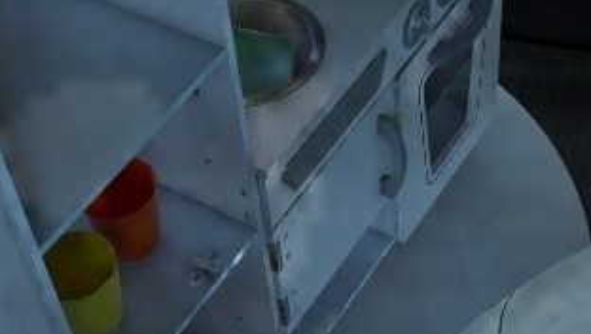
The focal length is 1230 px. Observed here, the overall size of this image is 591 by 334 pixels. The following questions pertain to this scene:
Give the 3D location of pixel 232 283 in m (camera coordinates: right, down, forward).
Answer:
(-0.067, 0.123, 1.300)

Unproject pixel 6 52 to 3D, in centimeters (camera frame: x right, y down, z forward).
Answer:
(-24.3, -9.6, 102.6)

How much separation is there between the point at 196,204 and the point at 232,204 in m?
0.05

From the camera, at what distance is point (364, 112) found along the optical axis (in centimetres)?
128.0

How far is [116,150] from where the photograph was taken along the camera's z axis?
941 millimetres

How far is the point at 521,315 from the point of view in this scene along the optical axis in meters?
0.57

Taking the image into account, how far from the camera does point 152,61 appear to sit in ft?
3.29

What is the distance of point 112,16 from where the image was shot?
1.04m

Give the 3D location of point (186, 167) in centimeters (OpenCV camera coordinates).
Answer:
(-10.5, 0.1, 118.3)

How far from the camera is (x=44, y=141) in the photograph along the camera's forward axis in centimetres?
95.4

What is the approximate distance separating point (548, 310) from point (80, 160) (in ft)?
1.57

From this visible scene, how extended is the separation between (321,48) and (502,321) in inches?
26.48

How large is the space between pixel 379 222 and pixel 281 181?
38.4cm

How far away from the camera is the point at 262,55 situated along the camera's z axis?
3.997 feet

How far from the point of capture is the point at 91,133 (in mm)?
955

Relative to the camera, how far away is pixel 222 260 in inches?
45.96
